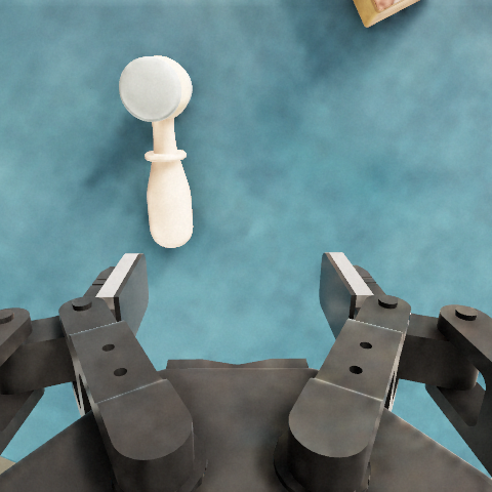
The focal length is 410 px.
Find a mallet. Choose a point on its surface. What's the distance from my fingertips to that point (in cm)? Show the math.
Where the fingertips would meet: at (234, 276), depth ≈ 15.6 cm
Mallet: at (147, 96), depth ≈ 21.7 cm
Forward = object depth - fingertip depth = 21.7 - 15.6 = 6.1 cm
Right of the fingertips ≈ -4.7 cm
Down from the fingertips ≈ -9.1 cm
Straight-line distance = sqrt(forward^2 + right^2 + down^2) = sqrt(6.1^2 + (-4.7)^2 + (-9.1)^2) = 11.9 cm
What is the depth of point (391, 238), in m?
0.304
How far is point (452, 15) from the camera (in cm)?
28.4
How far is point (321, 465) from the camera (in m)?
0.056
